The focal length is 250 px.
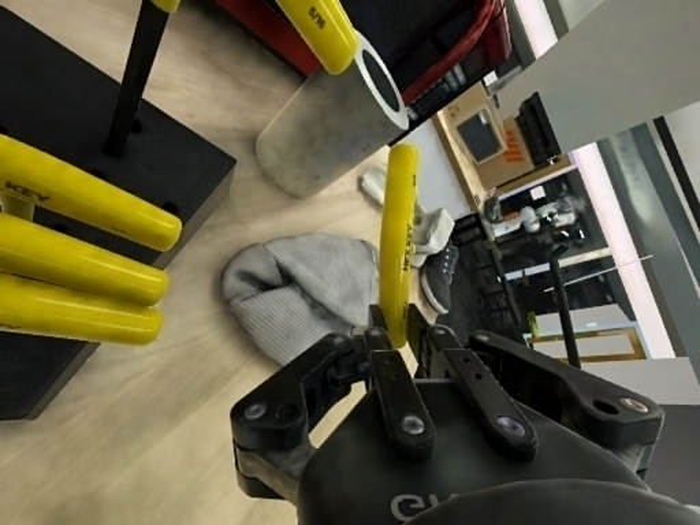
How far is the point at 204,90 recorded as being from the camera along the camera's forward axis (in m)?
0.267

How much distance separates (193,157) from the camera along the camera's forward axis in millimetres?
185

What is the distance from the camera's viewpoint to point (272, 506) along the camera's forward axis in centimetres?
19.1

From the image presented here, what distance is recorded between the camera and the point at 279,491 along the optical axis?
0.067m

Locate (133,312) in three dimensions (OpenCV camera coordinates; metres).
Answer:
(-0.072, 0.017, 0.082)

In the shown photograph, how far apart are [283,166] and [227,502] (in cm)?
29.8

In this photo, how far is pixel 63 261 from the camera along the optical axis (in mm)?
67

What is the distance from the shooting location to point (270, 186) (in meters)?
0.294

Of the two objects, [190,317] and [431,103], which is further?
[431,103]

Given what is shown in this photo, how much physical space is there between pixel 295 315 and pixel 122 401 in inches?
4.93

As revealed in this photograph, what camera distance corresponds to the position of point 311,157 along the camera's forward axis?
0.263m

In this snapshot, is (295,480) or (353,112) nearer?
(295,480)

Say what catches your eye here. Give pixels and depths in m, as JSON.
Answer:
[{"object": "thickest small hex key", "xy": [70, 185], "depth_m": 0.069}, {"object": "thinnest small hex key", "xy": [100, 313], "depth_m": 0.075}, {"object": "grey cylinder", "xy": [335, 125], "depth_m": 0.233}, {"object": "dark grey shoe", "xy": [445, 261], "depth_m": 0.517}]

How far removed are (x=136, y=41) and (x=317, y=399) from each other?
0.164 metres

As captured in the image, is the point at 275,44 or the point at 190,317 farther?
the point at 275,44

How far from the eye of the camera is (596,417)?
7.1 cm

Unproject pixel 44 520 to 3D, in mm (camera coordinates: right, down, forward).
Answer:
(-147, 124, 118)

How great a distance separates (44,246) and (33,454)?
0.451ft
